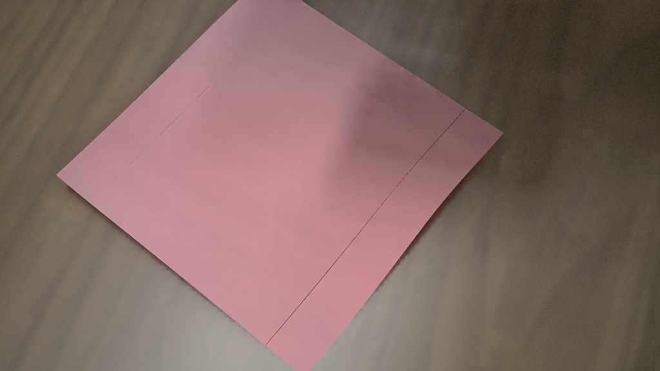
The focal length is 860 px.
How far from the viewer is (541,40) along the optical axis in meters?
0.22

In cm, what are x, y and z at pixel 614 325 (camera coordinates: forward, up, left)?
(18.6, -3.0, -6.2)

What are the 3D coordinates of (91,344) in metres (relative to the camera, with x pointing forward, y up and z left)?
(0.190, -0.035, 0.053)

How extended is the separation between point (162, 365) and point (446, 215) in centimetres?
7.2

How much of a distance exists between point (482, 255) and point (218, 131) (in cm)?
7.0

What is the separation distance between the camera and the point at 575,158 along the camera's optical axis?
0.20 metres

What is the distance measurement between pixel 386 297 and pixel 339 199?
1.01 inches

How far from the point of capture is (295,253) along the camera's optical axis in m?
0.20

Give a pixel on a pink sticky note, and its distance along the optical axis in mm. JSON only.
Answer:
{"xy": [218, 183], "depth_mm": 203}

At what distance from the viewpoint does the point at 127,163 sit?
20.6 cm

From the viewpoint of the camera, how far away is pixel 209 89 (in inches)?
8.45

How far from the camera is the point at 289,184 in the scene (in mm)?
203

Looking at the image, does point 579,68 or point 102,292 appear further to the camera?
point 579,68

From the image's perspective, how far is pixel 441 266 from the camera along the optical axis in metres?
0.19

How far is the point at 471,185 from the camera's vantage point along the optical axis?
202 millimetres

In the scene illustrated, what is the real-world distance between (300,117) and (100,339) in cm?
7.0
